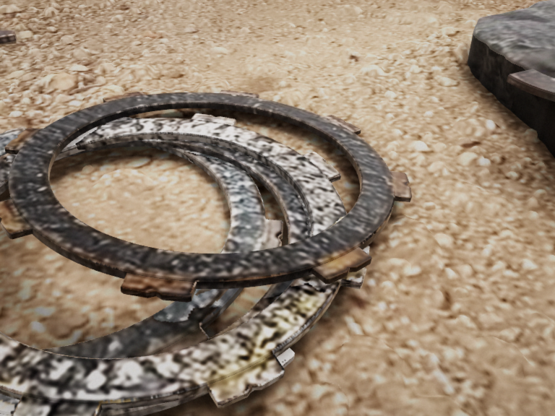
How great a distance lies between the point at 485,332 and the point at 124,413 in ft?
0.281

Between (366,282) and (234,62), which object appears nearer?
(366,282)

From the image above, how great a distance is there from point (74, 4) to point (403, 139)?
0.227 metres

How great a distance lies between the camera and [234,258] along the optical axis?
0.429 feet

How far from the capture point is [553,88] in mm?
178

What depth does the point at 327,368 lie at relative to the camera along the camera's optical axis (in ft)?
0.414

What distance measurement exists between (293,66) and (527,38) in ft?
0.325

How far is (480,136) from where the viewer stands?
204 millimetres

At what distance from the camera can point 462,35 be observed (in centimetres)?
28.2

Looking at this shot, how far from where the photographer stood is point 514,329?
0.134m

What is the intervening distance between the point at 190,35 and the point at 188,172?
0.416 feet

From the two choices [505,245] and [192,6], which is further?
[192,6]

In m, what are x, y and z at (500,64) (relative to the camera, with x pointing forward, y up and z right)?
(0.223, 0.058, 0.090)

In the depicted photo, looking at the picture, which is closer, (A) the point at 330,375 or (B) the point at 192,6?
(A) the point at 330,375

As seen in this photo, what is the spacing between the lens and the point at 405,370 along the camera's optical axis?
0.126 metres

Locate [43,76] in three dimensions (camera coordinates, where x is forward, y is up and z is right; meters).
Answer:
(0.239, 0.057, -0.101)

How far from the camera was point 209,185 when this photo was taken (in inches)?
7.09
